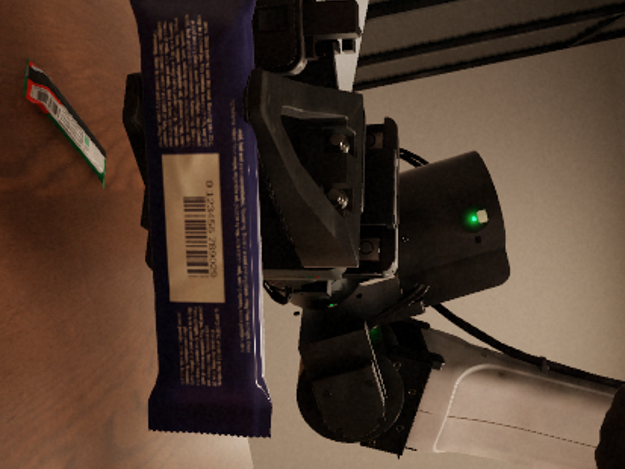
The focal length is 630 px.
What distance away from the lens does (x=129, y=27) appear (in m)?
0.783

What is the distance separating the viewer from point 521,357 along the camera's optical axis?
14.14 inches

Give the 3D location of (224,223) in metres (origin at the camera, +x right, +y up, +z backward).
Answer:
(-0.024, 0.003, -0.177)

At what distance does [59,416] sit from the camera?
1.409 ft

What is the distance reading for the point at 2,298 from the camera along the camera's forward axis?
0.389 m

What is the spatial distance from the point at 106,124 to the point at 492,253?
0.444 m

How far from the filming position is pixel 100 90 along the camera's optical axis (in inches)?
25.09

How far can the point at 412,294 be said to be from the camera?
32.1 centimetres

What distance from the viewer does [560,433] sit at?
34.4 centimetres

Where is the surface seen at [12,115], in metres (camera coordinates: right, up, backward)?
(-0.210, 0.083, -0.449)

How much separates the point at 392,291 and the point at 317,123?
5.79 inches

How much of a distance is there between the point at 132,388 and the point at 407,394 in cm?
32.0

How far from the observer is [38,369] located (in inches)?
16.32

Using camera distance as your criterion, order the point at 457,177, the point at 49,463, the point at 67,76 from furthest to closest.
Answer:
the point at 67,76 > the point at 49,463 > the point at 457,177

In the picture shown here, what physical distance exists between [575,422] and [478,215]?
13.2 cm

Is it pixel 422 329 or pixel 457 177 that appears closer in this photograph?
pixel 457 177

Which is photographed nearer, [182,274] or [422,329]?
[182,274]

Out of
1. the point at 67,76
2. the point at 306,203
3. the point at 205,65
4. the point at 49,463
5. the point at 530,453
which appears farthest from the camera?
the point at 67,76

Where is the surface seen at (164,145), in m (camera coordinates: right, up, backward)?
(-0.041, 0.025, -0.178)

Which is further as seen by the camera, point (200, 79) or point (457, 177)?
point (457, 177)

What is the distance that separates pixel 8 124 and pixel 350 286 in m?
0.269

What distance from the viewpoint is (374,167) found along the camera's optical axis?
0.246 meters

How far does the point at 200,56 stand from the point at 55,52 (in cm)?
43.0
